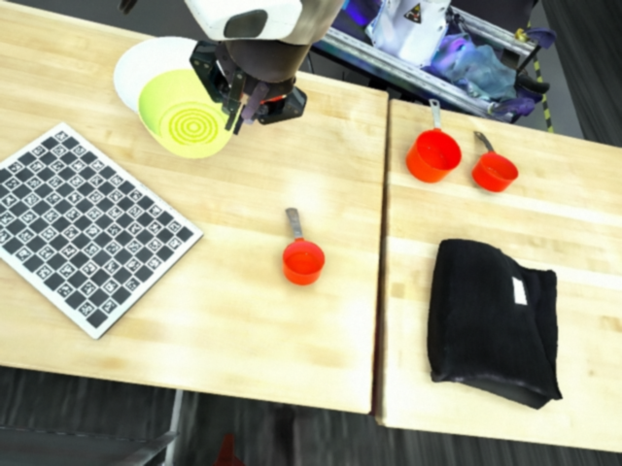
Query: Give me the range from the camera to the red measuring cup at column 501, row 170. Use cm. Number only.
Result: 67.9
Query: As seen in the photo, which lies farther from the camera: the surface at column 615, row 255 or the black folded cloth at column 502, row 307?
Result: surface at column 615, row 255
Query: Kindly provide the distance between the surface at column 28, row 453 and the red measuring cup at column 501, row 170. Use cm. Number only.
Result: 105.3
Query: What is the depth value of the surface at column 584, row 249? Use cm. Number only.
Result: 65.9
Query: Now determine: the surface at column 192, row 279 or the surface at column 345, row 168, which is farther from the camera?
Result: surface at column 345, row 168
Query: Checking: how far is the surface at column 192, row 279 from the black folded cloth at column 502, row 307? Use cm. Number only.
Result: 46.3
Query: I need to know which of the surface at column 28, row 453 and the surface at column 205, row 28 is farther from the camera.
Result: surface at column 28, row 453
Query: Please estimate how far the surface at column 345, row 168 lies from the surface at column 205, row 28. Use cm. Number only.
Result: 41.8
